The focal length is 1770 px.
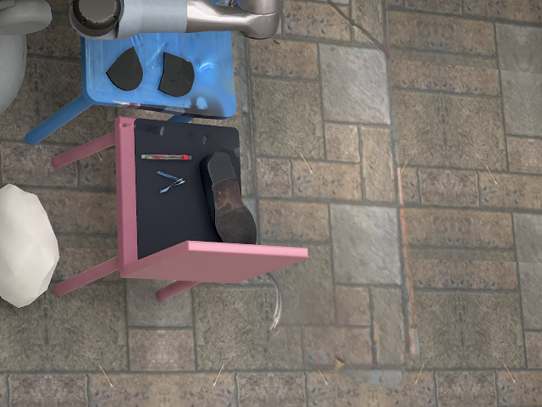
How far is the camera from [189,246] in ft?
12.946

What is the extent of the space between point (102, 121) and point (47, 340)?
622 millimetres

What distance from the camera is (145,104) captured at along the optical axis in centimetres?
429.5

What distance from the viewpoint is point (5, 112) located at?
4.621 m

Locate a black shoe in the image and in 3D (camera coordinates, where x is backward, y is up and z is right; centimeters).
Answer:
(229, 225), at (-432.7, -5.3, -10.1)

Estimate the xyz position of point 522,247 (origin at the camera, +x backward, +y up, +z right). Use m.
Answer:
(-5.392, -0.133, 0.767)

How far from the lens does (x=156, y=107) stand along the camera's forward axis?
4309mm

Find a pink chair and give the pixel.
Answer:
(182, 254)

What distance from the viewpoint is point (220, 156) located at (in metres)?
4.328

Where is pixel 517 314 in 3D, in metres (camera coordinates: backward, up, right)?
(-5.332, -0.334, 0.745)

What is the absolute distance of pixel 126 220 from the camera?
4.253 m

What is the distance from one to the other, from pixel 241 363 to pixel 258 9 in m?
1.389

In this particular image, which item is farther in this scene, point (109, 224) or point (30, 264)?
point (109, 224)

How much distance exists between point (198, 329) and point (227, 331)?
0.089 meters

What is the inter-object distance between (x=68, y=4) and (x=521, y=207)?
156.6 cm

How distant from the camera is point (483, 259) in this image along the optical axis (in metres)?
5.309

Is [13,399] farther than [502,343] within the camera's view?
No

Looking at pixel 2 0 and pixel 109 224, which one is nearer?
pixel 2 0

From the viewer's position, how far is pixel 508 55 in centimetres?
551.8
